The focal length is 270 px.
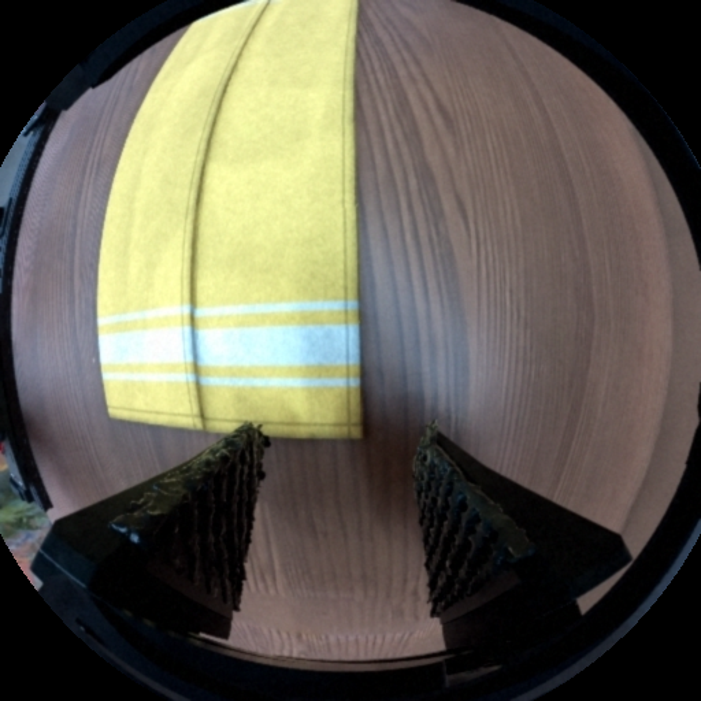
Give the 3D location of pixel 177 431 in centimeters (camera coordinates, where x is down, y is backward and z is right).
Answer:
(5.2, -14.3, -11.0)

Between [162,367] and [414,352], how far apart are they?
14.2cm

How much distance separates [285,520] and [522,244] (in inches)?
8.76

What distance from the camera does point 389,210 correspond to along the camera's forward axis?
0.128m

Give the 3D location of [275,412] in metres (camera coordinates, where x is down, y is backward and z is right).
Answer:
(0.033, -0.136, -0.039)

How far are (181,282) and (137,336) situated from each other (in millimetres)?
47

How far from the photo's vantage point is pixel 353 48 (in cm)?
11.0

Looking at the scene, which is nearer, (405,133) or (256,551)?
(405,133)

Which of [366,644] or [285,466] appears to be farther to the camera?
[366,644]

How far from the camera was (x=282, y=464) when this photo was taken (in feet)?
0.471

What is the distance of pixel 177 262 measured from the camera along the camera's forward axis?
12.6cm

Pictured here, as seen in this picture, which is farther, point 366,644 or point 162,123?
point 366,644

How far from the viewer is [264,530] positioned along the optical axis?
150 millimetres

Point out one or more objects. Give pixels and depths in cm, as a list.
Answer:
- towel (212, 247): 12.8 cm

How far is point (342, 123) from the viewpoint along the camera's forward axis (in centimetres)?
11.9

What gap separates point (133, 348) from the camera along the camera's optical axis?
0.132 m

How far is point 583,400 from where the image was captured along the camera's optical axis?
0.136m
